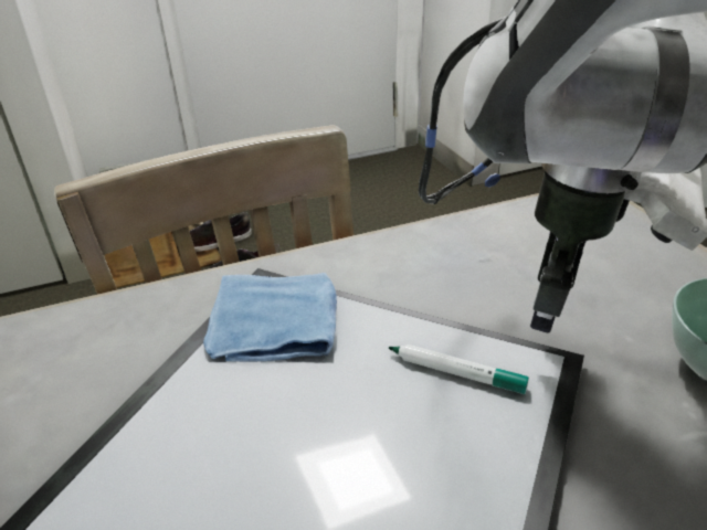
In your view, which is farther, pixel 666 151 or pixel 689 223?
pixel 689 223

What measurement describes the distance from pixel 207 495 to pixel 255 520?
54mm

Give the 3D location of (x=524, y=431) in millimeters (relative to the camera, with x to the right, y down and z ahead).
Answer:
(169, 164, 587)

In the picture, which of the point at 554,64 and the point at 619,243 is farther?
the point at 619,243

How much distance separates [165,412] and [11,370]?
0.218 meters

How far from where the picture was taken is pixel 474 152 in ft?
8.304

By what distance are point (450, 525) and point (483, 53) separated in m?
0.380

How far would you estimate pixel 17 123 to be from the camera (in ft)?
5.770

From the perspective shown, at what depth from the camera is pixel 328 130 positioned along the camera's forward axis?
925 millimetres

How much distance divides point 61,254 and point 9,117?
48.8 centimetres

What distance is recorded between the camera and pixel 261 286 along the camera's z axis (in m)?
0.759

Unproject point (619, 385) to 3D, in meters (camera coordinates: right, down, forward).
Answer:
(0.291, 0.133, 0.650)

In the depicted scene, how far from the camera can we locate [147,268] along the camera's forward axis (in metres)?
0.865

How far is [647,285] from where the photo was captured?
31.27 inches

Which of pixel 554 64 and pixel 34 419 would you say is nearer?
pixel 554 64

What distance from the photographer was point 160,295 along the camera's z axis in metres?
0.800

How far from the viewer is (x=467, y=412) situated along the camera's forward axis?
0.607 meters

